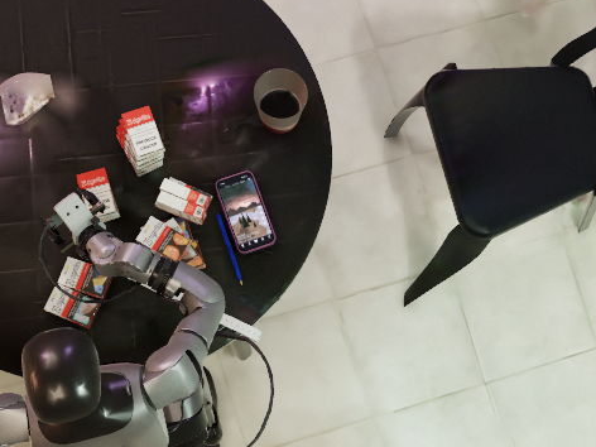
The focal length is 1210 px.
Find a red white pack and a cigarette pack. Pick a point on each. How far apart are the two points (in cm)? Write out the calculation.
Red white pack: at (182, 211), depth ≈ 230.4 cm
Cigarette pack: at (150, 138), depth ≈ 231.5 cm
Gap across the image ≈ 15.4 cm
Depth gap = 231.5 - 230.4 = 1.1 cm
Straight-line distance = √(gap across the image² + depth gap²) = √(15.4² + 1.1²) = 15.4 cm
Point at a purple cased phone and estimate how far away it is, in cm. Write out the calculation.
Location: (255, 231)
Edges: (232, 175), (258, 249)
Apparent span = √((258 - 232)² + (249 - 175)²) = 78 px
True span ≈ 16.0 cm
Depth = focal length · true span / apparent span = 1210 · 16.0 / 78 = 248.2 cm
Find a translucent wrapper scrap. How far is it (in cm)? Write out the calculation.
Location: (15, 89)
Edges: (22, 73), (31, 116)
Apparent span = √((31 - 22)² + (116 - 73)²) = 44 px
True span ≈ 9.0 cm
Depth = focal length · true span / apparent span = 1210 · 9.0 / 44 = 247.5 cm
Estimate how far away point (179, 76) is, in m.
2.467
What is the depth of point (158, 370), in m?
1.977
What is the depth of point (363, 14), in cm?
336.8
